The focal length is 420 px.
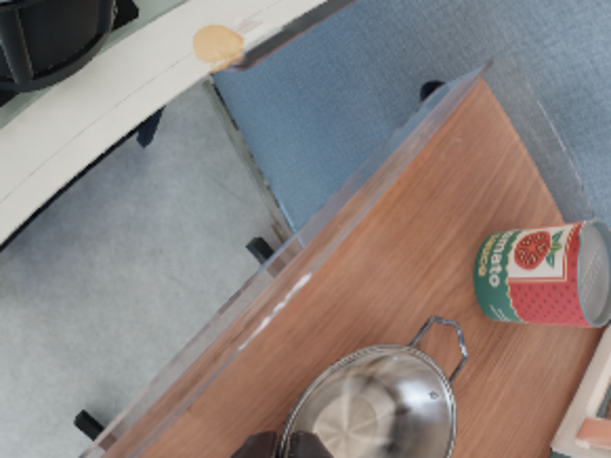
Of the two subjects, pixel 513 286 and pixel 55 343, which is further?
pixel 55 343

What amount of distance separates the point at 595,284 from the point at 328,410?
0.18 m

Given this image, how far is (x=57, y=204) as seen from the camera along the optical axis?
73.8 centimetres

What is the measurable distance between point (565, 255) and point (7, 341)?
2.917 feet

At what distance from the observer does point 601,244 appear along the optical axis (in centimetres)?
22.3

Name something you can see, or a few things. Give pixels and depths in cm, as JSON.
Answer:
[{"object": "tomato can", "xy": [542, 269], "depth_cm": 21.6}]

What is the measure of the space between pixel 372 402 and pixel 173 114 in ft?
2.65

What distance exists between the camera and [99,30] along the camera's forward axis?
0.510 ft

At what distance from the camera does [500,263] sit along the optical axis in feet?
0.81

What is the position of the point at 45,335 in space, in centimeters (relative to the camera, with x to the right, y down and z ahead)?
(-51.2, 21.1, 70.2)

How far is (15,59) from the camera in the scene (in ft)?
0.40

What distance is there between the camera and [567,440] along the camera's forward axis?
0.943 feet

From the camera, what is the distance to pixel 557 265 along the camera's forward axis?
207mm

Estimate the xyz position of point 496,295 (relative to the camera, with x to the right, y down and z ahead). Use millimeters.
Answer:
(122, 43, 248)

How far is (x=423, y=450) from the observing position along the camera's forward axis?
7.59 inches

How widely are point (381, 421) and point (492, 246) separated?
5.32 inches

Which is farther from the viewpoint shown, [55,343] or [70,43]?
[55,343]
